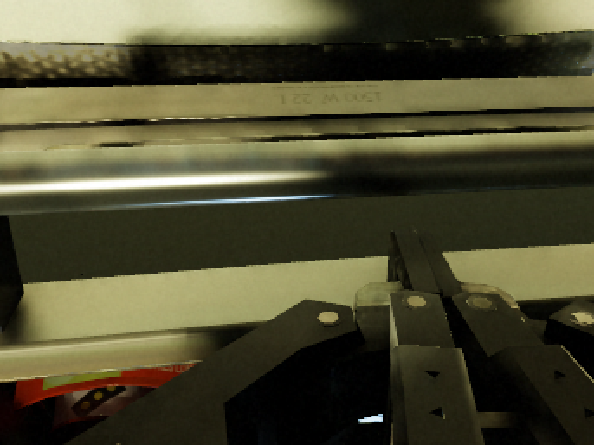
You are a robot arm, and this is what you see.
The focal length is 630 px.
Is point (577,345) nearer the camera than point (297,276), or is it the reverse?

Point (577,345).

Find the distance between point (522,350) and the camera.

3.9 inches.

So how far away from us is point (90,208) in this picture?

6.1 inches.

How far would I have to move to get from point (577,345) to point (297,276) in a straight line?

3.4 inches.

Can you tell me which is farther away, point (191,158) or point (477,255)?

Point (477,255).

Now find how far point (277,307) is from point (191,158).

1.8 inches.

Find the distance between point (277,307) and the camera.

6.7 inches.

